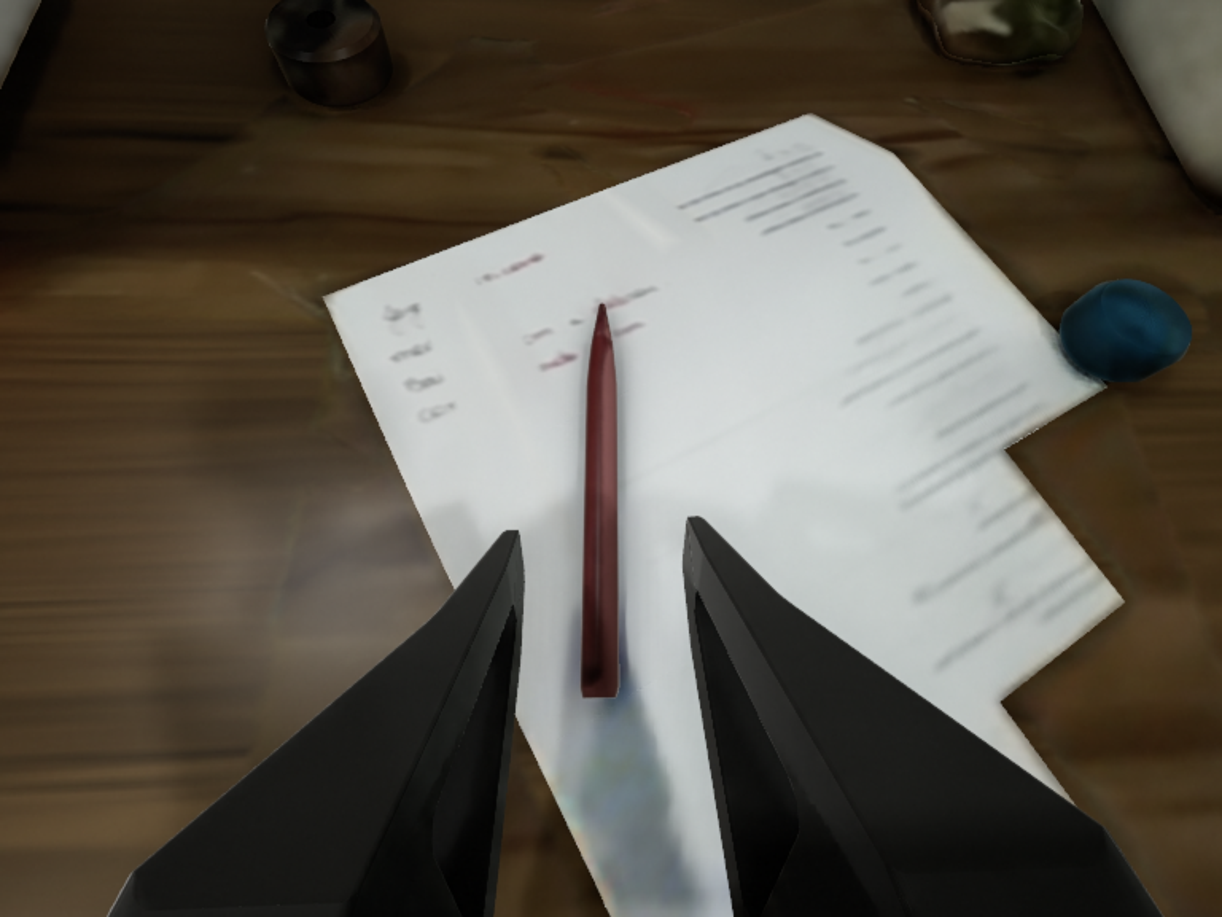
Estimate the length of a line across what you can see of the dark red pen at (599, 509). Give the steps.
Real size ≈ 11.3 cm
Edge pixels: (599, 304), (599, 698)
Size in the image = 698 - 304 = 394 px
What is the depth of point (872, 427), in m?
0.175
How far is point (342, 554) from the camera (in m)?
0.153
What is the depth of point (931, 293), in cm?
19.5
